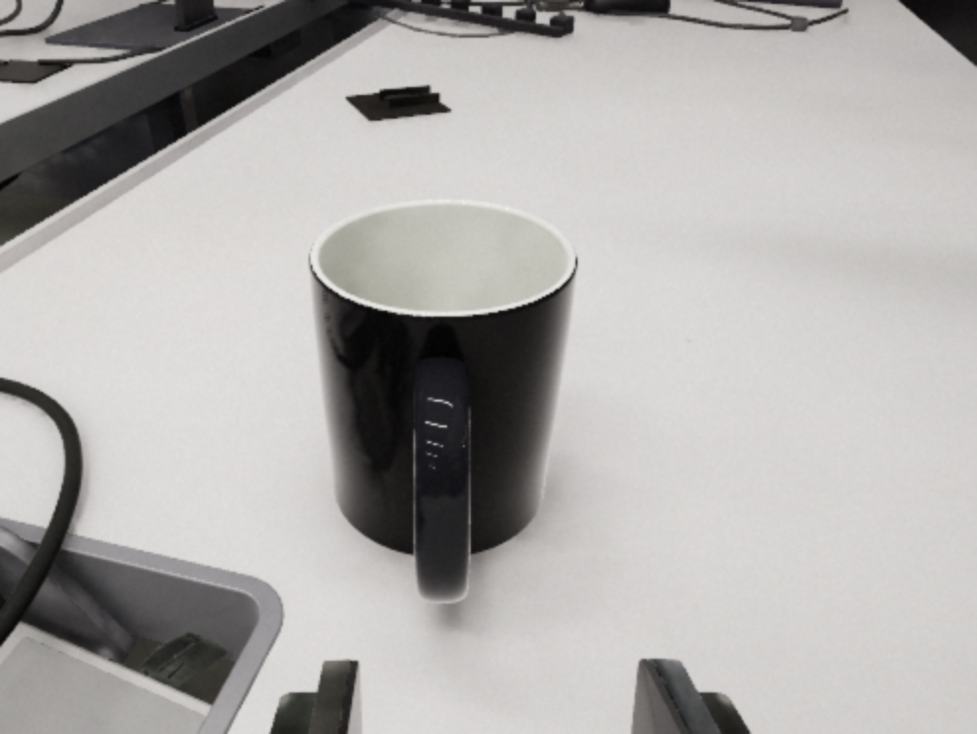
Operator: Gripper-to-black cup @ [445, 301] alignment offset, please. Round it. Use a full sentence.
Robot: The sideways and vertical offset from the gripper's axis to the black cup @ [445, 301] is 0 inches to the left and 2 inches up.
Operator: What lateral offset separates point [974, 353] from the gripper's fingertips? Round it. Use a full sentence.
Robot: Relative to the jaws, the side-to-side position of point [974, 353] is 10 inches to the right.
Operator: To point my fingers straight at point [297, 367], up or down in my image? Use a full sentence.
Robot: As shown by the wrist cam, the gripper reaches point [297, 367] in aim by moving up.
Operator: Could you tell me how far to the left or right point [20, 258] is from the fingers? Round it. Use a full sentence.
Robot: Compared with the fingertips, point [20, 258] sits off to the side by 10 inches to the left.
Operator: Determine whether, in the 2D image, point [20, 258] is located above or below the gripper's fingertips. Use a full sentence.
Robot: Point [20, 258] appears above the gripper's fingertips in the 2D image.
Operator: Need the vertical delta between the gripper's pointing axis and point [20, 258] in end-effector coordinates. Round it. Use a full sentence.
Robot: In the end effector frame, the vertical misalignment between the approach axis and point [20, 258] is 2 inches up.
